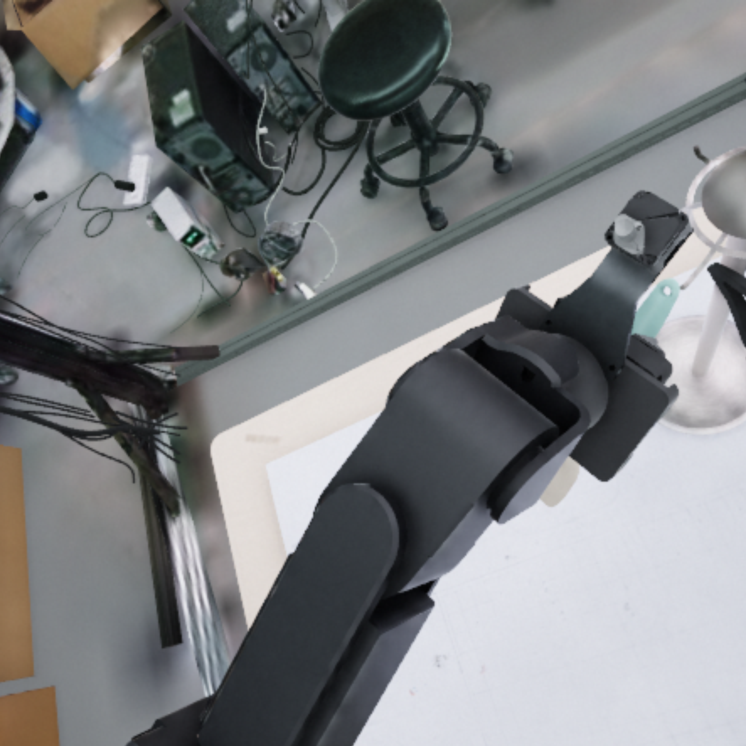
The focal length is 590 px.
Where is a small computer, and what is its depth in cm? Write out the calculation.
Position in the image: (226, 34)
Endpoints: (235, 72), (276, 38)
Apparent span = √((276 - 235)² + (72 - 38)²) = 53 px
True span ≈ 14.7 cm
Depth = focal length · true span / apparent span = 590 · 14.7 / 53 = 163.6 cm
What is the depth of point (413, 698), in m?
0.745
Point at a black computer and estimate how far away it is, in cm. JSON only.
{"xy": [194, 81], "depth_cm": 160.9}
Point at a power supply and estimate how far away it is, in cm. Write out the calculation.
Position in the image: (191, 219)
Endpoints: (162, 192), (211, 257)
Apparent span = √((211 - 162)² + (257 - 192)²) = 81 px
True span ≈ 24.4 cm
Depth = focal length · true span / apparent span = 590 · 24.4 / 81 = 177.7 cm
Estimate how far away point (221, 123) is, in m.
1.671
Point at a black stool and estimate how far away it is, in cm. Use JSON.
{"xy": [364, 54], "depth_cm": 129.3}
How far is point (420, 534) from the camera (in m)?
0.246
